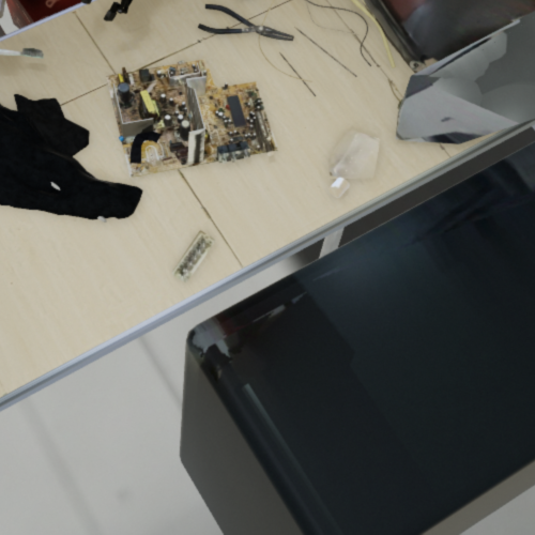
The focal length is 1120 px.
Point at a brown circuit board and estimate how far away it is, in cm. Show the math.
Pixel: (217, 134)
Endpoints: (117, 123), (263, 102)
Size in pixels = √((263 − 117)² + (123 − 102)²) = 148 px
True size ≈ 25.8 cm
Distance from the camera = focal length × true size ÷ size in pixels = 1120 × 25.8 ÷ 148 = 195.2 cm
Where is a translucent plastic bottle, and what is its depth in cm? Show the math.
Pixel: (344, 161)
Endpoints: (330, 155), (375, 170)
Size in pixels = √((375 − 330)² + (170 − 155)²) = 47 px
True size ≈ 8.0 cm
Distance from the camera = focal length × true size ÷ size in pixels = 1120 × 8.0 ÷ 47 = 190.6 cm
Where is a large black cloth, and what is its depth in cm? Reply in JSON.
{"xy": [1, 137], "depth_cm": 184.1}
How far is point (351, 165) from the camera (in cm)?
187.8
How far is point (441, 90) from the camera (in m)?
1.87
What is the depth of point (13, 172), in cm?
182.7
